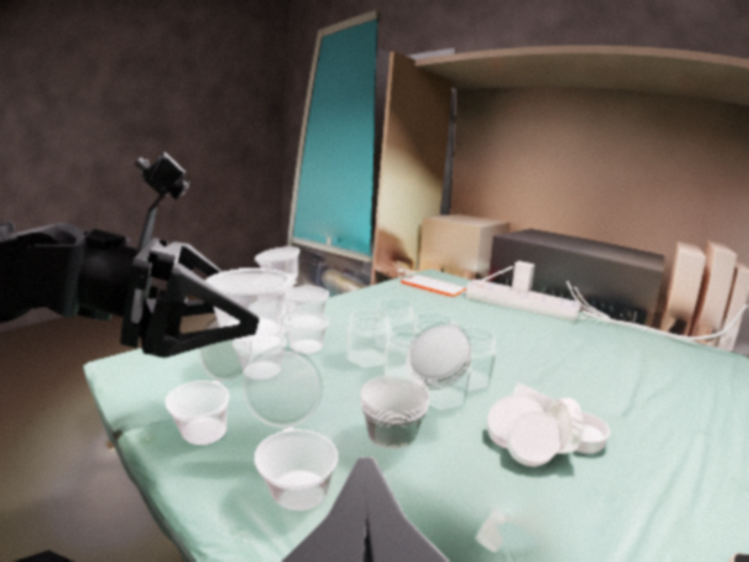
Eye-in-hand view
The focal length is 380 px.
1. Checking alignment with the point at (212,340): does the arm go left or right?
left
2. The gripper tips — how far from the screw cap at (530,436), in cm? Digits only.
30.3
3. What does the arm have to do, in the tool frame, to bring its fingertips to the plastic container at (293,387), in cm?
left 6.9, down 10.7, forward 21.1
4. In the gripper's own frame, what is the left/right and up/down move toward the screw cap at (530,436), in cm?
right 15.9, down 16.6
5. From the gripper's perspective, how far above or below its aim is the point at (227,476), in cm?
down 18.3
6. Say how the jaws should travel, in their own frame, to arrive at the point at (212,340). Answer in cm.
left 11.7, down 3.9, forward 16.4
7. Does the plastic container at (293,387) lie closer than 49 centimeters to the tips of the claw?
Yes
